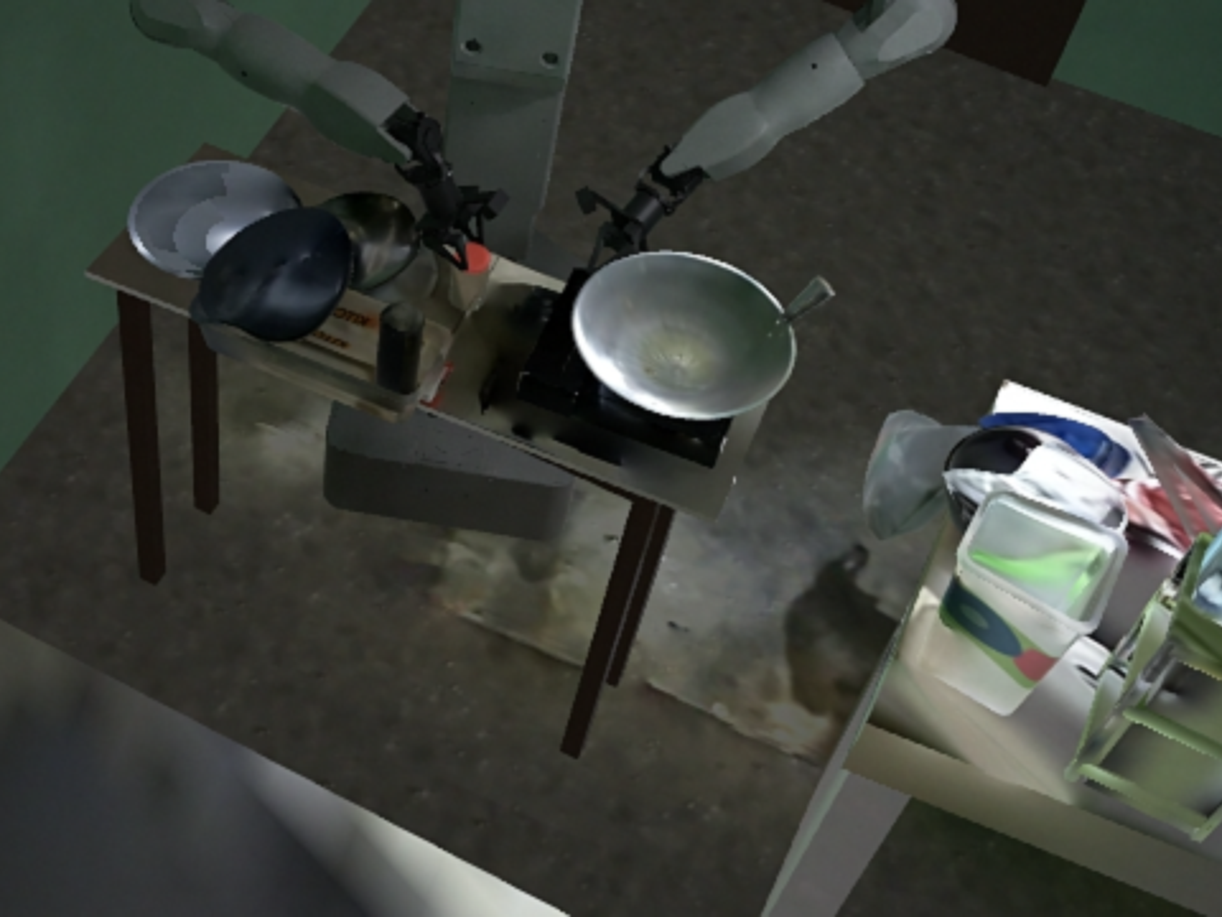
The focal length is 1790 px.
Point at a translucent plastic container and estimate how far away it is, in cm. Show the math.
Position in the image: (1017, 604)
Endpoints: (949, 578), (1088, 634)
Span in pixels = √((1088 - 949)² + (634 - 578)²) = 150 px
Actual span ≈ 18.6 cm
Distance from the camera = focal length · actual span / span in pixels = 1790 · 18.6 / 150 = 222.0 cm
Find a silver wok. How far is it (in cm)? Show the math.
Position in the image: (668, 350)
Endpoints: (573, 316), (796, 354)
Span in pixels = √((796 - 573)² + (354 - 316)²) = 226 px
Actual span ≈ 33.6 cm
Distance from the camera = focal length · actual span / span in pixels = 1790 · 33.6 / 226 = 266.1 cm
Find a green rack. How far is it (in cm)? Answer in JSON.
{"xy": [1179, 770], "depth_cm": 231.6}
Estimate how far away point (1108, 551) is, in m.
2.37
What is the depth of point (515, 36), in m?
2.69
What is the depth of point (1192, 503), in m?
2.70
